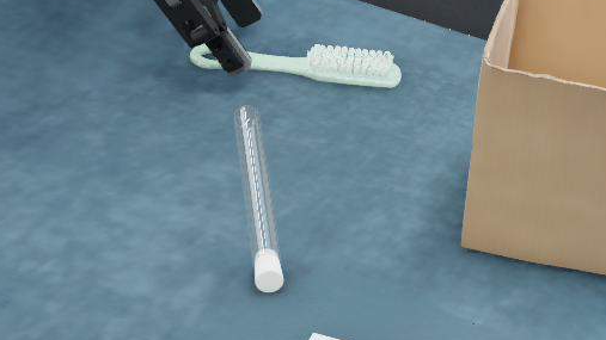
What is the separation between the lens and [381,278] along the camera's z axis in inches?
66.99

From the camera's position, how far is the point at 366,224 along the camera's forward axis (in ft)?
5.755

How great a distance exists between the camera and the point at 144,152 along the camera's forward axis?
1813 mm

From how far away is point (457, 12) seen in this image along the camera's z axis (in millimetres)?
2110

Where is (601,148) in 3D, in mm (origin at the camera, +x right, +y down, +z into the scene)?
(206, -15, 1658)

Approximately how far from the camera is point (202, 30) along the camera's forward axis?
1.836 metres

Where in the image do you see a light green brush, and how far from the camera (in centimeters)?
(386, 72), 191.1 centimeters

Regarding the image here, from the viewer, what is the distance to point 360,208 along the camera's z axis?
5.811 ft

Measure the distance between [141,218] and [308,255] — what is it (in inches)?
4.93

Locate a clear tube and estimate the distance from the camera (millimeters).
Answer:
(252, 174), 1763 millimeters

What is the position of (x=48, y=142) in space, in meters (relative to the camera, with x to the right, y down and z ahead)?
(-0.190, -0.020, 1.815)

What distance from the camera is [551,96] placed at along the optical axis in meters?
1.643

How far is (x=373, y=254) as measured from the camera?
1724 millimetres

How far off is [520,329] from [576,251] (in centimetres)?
8.4
